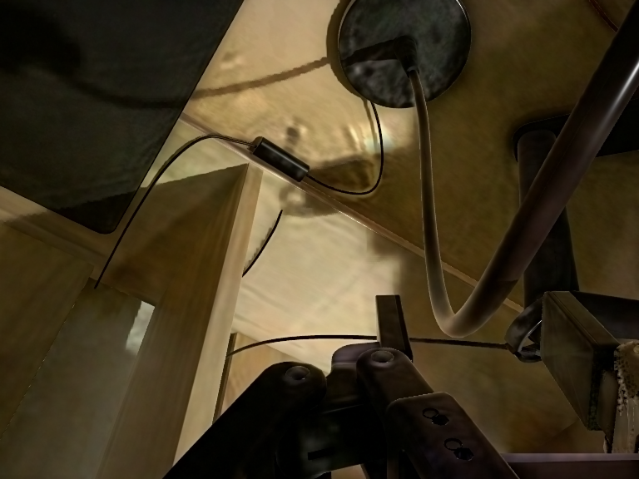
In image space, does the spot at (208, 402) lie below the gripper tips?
Yep.
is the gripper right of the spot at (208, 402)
yep
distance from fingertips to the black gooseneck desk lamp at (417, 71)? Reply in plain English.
32.6 centimeters in a straight line.
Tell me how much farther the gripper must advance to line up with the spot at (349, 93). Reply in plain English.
41.7 centimeters forward.
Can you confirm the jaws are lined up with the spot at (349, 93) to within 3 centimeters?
nope
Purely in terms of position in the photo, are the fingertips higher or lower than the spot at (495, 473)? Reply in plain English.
In the photo, the fingertips appear higher than the spot at (495, 473).
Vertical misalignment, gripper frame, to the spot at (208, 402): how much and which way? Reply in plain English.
A correction of 12.4 centimeters down.
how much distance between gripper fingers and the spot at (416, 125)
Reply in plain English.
43.2 centimeters, roughly.
